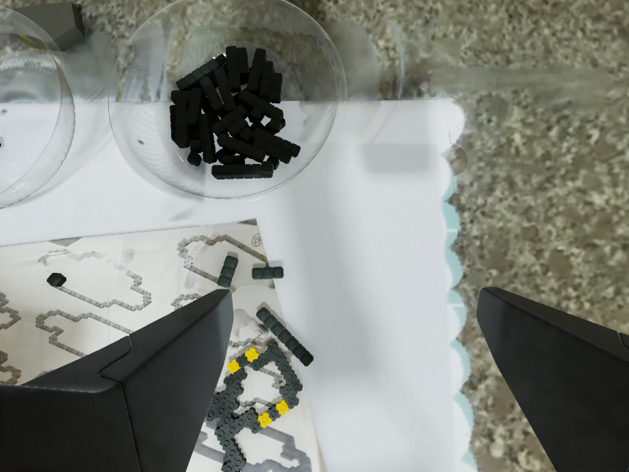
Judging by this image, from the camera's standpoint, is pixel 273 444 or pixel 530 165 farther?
pixel 530 165

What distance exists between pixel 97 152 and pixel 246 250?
148mm

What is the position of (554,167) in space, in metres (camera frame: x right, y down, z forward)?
(0.195, -0.056, 0.301)

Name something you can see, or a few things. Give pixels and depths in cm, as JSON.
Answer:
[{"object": "long black block", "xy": [231, 62], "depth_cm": 29.7}]

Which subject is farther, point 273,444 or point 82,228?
point 82,228

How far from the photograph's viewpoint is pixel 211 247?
0.928ft

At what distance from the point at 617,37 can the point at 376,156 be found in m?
0.241

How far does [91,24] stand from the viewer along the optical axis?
0.322 m

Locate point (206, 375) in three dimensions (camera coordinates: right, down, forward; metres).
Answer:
(-0.025, 0.033, 0.087)

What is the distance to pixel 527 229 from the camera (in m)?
0.291

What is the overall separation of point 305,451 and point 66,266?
0.222 m

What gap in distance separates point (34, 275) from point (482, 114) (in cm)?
37.6

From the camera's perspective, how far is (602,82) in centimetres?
31.5

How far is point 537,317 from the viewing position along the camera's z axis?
0.266ft

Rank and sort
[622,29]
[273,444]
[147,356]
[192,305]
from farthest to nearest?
[622,29]
[273,444]
[192,305]
[147,356]

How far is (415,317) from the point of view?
0.910 feet

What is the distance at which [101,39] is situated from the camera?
32.0cm

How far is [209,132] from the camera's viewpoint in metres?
0.289
